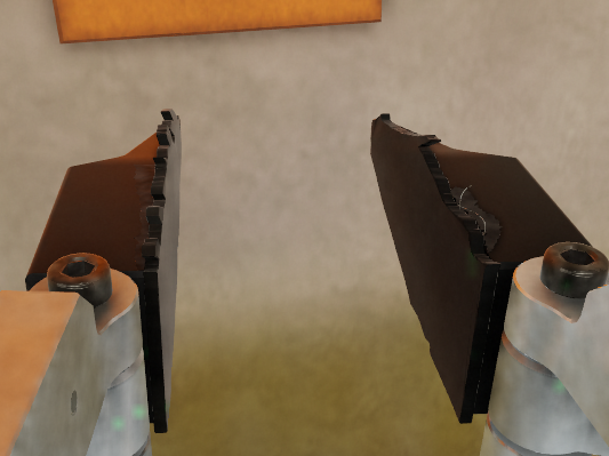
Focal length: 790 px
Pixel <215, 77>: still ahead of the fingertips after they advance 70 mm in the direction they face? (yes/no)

Yes.

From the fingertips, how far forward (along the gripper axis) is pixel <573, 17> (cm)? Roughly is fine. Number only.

19

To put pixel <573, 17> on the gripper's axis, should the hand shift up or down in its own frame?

down

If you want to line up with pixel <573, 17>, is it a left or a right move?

right

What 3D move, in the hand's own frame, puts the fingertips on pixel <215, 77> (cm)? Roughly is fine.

left by 1, then down by 4, then forward by 15

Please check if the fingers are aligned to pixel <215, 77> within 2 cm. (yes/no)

No.

